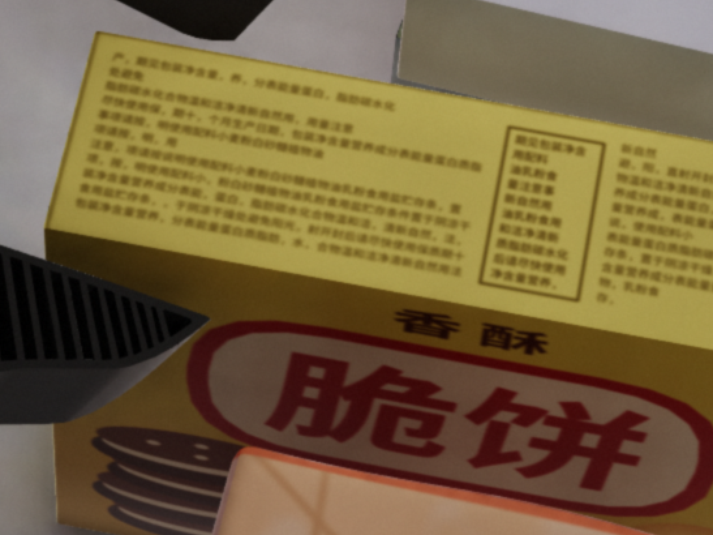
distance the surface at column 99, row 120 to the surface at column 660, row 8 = 4.2 in
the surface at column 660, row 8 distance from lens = 25.1 in
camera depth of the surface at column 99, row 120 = 24.0 in
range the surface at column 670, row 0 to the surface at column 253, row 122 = 3.3 in
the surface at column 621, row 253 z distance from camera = 23.7 in
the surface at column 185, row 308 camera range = 23.0 in
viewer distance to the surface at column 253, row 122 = 24.1 in
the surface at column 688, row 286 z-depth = 23.6 in
